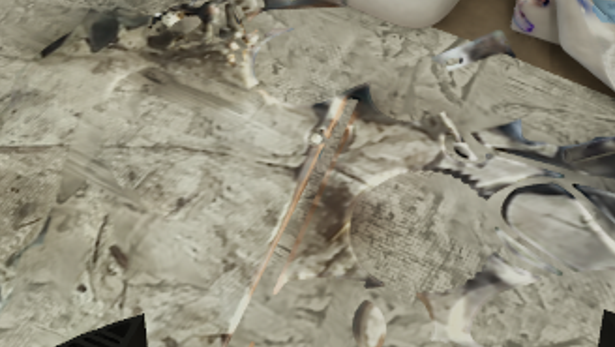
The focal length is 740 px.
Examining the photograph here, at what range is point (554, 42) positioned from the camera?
499 mm

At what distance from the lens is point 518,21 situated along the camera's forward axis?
50.0 cm

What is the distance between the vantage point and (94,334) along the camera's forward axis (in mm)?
153

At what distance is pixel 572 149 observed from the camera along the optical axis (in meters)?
0.447

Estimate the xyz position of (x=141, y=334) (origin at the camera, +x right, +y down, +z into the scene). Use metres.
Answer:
(-0.034, 0.033, 0.157)

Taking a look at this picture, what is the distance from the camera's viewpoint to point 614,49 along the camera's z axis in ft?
1.450

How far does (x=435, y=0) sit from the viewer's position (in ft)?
1.646

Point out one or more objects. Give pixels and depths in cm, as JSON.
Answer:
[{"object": "crumpled whitish package", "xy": [614, 23], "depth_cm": 43.8}]

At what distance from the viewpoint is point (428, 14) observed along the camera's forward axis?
1.666 feet

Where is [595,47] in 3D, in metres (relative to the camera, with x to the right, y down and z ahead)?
(0.181, -0.079, 0.451)

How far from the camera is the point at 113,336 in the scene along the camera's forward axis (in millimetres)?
152
